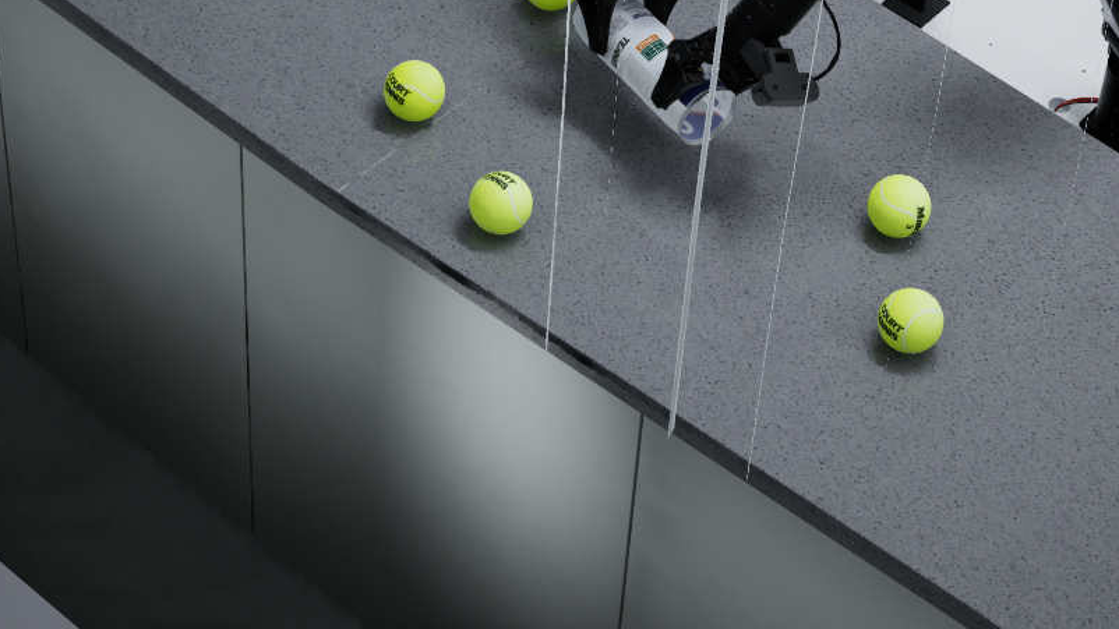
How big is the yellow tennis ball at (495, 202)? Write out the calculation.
True size: about 6.8 cm
Edge pixels: (468, 202), (532, 202)
Size in pixels = 532 - 468 = 64 px
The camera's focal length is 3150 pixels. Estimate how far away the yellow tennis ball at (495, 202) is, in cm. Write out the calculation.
Depth = focal length * true size / size in pixels = 3150 * 6.8 / 64 = 334.7 cm
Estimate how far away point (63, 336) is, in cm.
419.7
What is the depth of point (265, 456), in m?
3.957
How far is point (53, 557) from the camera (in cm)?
409.3
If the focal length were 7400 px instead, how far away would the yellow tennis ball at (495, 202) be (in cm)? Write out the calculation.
Depth = focal length * true size / size in pixels = 7400 * 6.8 / 64 = 786.2 cm
